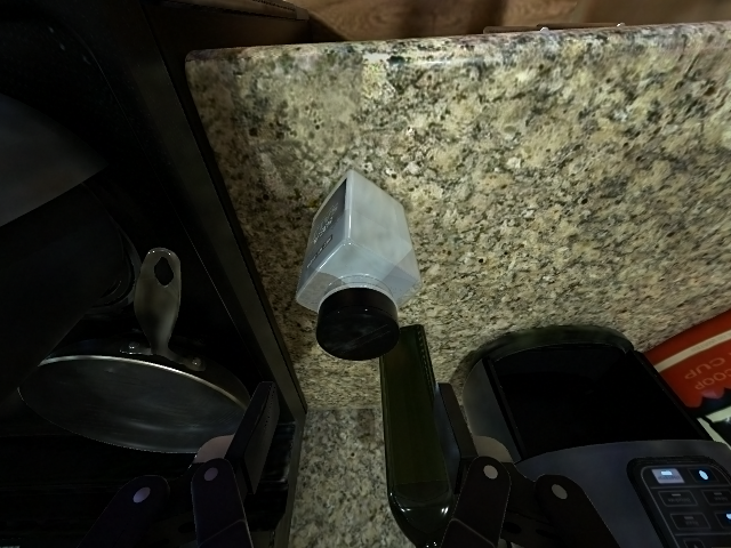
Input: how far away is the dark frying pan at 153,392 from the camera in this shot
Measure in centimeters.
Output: 42.8 cm
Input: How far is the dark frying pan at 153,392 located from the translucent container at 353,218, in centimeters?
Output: 43.2 cm
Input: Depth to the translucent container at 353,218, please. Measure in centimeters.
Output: 20.9 cm
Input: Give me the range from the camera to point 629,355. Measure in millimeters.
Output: 455 mm
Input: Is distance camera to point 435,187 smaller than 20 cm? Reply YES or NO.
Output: NO
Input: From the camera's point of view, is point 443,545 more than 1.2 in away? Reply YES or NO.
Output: YES
